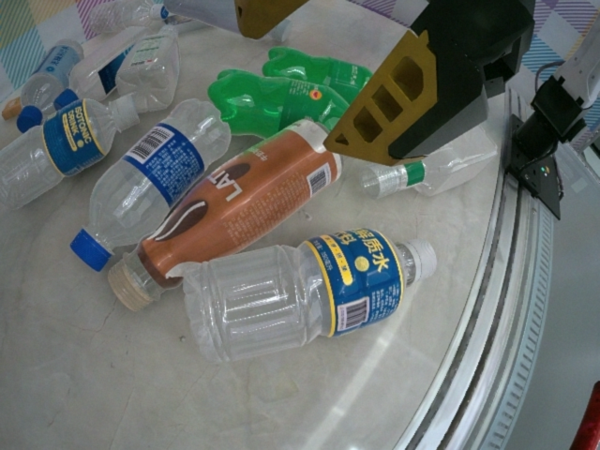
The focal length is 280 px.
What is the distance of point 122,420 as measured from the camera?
13.1cm

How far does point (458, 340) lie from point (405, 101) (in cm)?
21.7

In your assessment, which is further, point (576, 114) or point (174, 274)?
point (576, 114)

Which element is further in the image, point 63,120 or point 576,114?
point 576,114

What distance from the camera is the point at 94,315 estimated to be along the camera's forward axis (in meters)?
0.161

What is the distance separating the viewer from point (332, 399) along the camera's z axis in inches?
6.53

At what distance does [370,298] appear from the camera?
0.143 m

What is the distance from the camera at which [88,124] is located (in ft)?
0.566

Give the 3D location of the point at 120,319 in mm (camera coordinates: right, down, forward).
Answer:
(-132, 69, 165)

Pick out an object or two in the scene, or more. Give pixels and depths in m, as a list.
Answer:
- clear plastic bottle (59,151): 0.163 m
- brown plastic bottle (232,196): 0.162 m

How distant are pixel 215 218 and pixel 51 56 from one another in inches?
13.72

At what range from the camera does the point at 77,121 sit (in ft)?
0.543

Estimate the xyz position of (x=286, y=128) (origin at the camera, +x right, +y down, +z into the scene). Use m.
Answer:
(-0.010, -0.070, 0.193)

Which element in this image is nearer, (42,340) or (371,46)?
(42,340)

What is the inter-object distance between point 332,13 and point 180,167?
0.519 m

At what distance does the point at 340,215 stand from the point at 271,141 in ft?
0.294

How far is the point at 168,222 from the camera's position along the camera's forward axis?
0.533 feet

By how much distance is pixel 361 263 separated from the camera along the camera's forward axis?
0.145 m
